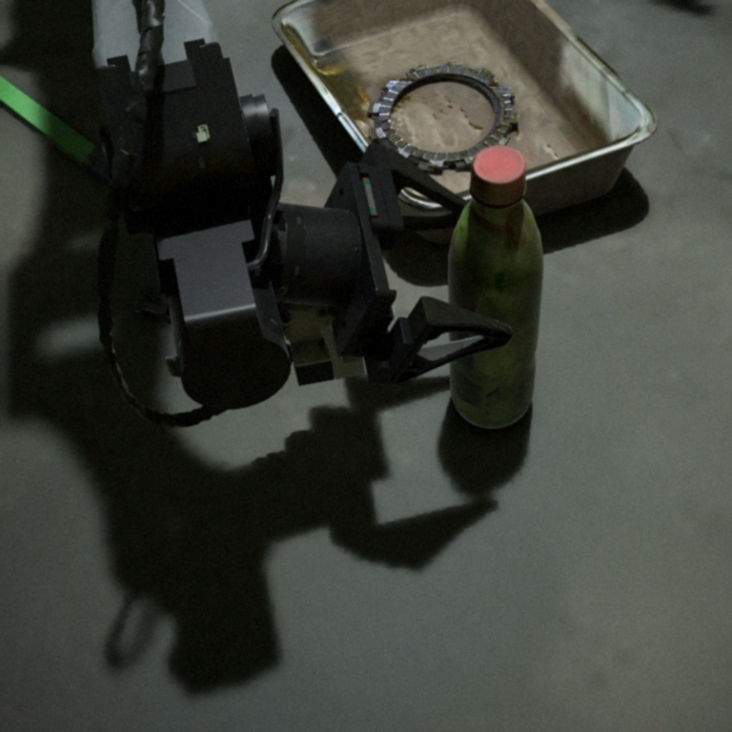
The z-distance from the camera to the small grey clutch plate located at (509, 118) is 102 centimetres.
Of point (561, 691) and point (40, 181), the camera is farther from point (40, 181).
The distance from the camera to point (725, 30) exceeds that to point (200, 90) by 46 centimetres.
